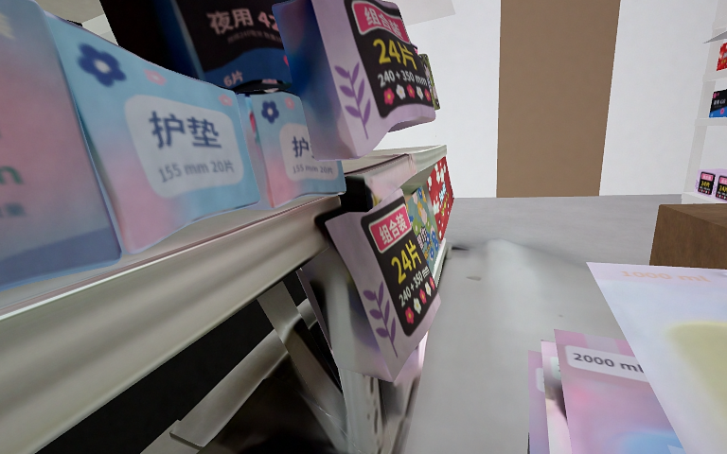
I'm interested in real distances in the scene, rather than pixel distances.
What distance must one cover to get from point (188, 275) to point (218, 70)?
15.4 cm

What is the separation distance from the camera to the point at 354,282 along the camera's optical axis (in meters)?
0.335

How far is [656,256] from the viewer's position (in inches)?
51.22

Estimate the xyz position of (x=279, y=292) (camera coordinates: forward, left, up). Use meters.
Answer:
(0.470, 0.127, -0.099)

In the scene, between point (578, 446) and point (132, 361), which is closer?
point (132, 361)

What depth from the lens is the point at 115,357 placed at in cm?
13.3

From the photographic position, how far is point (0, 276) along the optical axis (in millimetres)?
110

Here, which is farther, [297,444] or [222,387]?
[222,387]

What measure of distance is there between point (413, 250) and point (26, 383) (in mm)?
389

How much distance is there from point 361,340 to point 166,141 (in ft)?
0.936

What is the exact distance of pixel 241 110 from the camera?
23.6 cm

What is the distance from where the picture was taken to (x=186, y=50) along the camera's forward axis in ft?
0.722

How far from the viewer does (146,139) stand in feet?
0.506

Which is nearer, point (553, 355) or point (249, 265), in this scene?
point (249, 265)

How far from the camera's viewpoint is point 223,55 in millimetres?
229

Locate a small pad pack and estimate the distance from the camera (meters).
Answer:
(164, 152), 0.160 meters

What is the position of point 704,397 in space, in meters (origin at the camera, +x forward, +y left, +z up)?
(0.129, -0.141, -0.071)

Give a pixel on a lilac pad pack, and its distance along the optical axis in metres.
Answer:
(376,278), 0.343 metres
